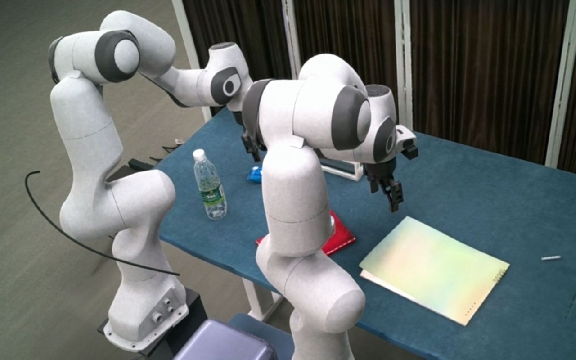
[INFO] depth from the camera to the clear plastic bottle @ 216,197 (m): 1.92
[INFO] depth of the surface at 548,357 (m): 1.49
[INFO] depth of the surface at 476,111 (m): 2.34
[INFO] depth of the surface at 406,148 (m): 1.65
